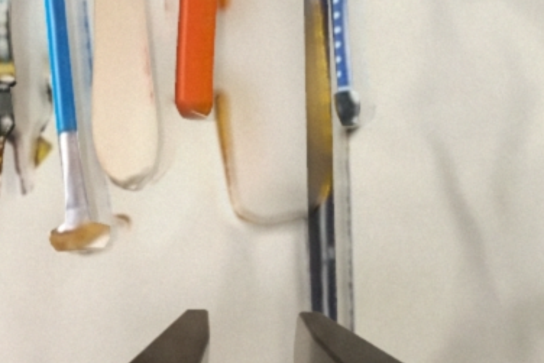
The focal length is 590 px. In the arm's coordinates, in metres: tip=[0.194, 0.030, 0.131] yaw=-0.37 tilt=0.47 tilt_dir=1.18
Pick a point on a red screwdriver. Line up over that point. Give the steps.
Red screwdriver: pixel (204, 12)
Going straight down, the gripper lands at: (223, 323)
Gap right in the picture ≈ -0.009 m
Gap up in the picture ≈ 0.101 m
Picture right, in the arm's axes = (cos(yaw), sin(yaw)) = (cos(-0.37), sin(-0.37)) = (0.932, -0.362)
Picture up, in the arm's axes = (-sin(yaw), cos(yaw)) = (0.362, 0.932)
Move = gap right × picture right + gap up × picture up = -0.009 × (0.932, -0.362) + 0.101 × (0.362, 0.932) = (0.028, 0.097) m
Target = tip + move = (0.194, 0.030) + (0.028, 0.097) = (0.222, 0.127) m
Length of the move = √(0.028² + 0.097²) = 0.101 m
Lined up before moving (within 0.02 m)? 0.101 ≥ 0.02, so no
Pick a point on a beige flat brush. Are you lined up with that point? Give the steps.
Beige flat brush: pixel (112, 114)
Going straight down, the gripper lands at: (223, 323)
Gap right in the picture ≈ -0.039 m
Gap up in the picture ≈ 0.067 m
Picture right, in the arm's axes = (cos(yaw), sin(yaw)) = (cos(-0.37), sin(-0.37)) = (0.932, -0.362)
Picture up, in the arm's axes = (-sin(yaw), cos(yaw)) = (0.362, 0.932)
Move = gap right × picture right + gap up × picture up = -0.039 × (0.932, -0.362) + 0.067 × (0.362, 0.932) = (-0.012, 0.077) m
Target = tip + move = (0.194, 0.030) + (-0.012, 0.077) = (0.182, 0.107) m
Length of the move = √((-0.012)² + 0.077²) = 0.078 m
Lined up (within 0.02 m)? 0.078 ≥ 0.02, so no
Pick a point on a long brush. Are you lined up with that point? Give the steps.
Long brush: pixel (323, 180)
Going straight down, the gripper lands at: (223, 323)
Gap right in the picture ≈ 0.031 m
Gap up in the picture ≈ 0.047 m
Picture right, in the arm's axes = (cos(yaw), sin(yaw)) = (cos(-0.37), sin(-0.37)) = (0.932, -0.362)
Picture up, in the arm's axes = (-sin(yaw), cos(yaw)) = (0.362, 0.932)
Move = gap right × picture right + gap up × picture up = 0.031 × (0.932, -0.362) + 0.047 × (0.362, 0.932) = (0.046, 0.033) m
Target = tip + move = (0.194, 0.030) + (0.046, 0.033) = (0.240, 0.063) m
Length of the move = √(0.046² + 0.033²) = 0.057 m
Lined up (within 0.02 m)? 0.057 ≥ 0.02, so no
